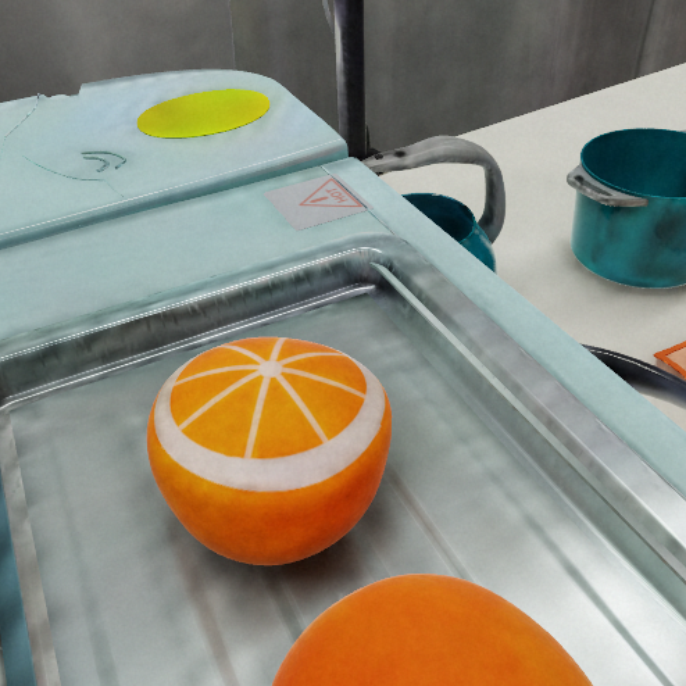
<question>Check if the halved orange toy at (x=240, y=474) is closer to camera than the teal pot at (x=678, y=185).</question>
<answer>yes</answer>
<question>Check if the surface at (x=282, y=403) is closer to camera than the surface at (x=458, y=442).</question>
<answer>yes</answer>
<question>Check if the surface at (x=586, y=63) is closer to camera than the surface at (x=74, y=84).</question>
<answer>no</answer>
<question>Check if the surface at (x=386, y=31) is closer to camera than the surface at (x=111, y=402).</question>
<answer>no</answer>
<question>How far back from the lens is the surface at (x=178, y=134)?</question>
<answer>32.4 centimeters</answer>
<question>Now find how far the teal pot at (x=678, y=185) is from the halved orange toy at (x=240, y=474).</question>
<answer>56.2 centimeters</answer>
